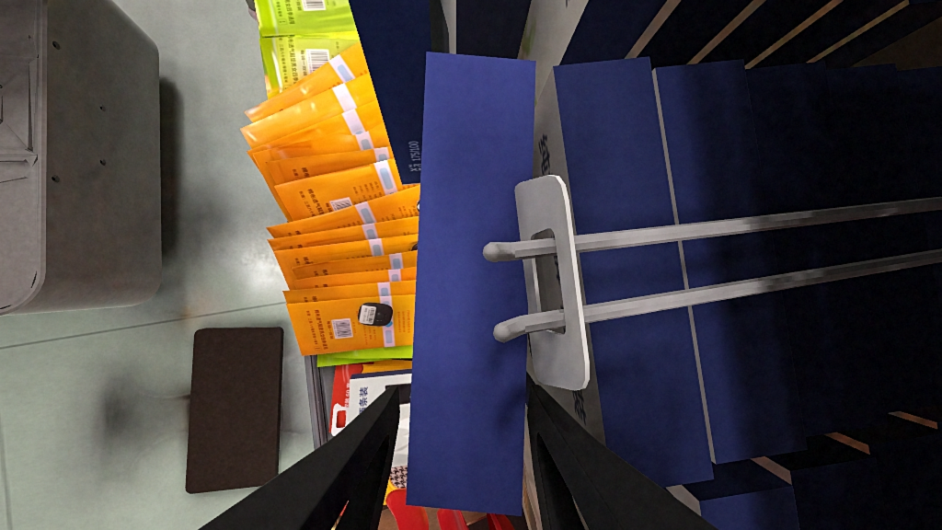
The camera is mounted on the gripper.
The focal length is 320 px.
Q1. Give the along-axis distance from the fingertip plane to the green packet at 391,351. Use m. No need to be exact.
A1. 0.34 m.

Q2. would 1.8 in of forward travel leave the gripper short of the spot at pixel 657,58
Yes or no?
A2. Yes.

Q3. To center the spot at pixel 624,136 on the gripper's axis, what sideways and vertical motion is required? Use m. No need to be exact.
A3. Right 0.05 m; up 0.09 m.

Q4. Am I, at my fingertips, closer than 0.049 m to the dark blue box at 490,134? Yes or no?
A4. No.

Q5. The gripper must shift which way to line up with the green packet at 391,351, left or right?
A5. Left.

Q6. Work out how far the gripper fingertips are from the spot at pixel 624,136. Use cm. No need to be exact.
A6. 10 cm.

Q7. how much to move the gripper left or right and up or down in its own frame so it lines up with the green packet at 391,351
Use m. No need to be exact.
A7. Left 0.13 m; down 0.23 m.

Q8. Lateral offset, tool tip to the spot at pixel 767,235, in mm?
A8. Right 97 mm.

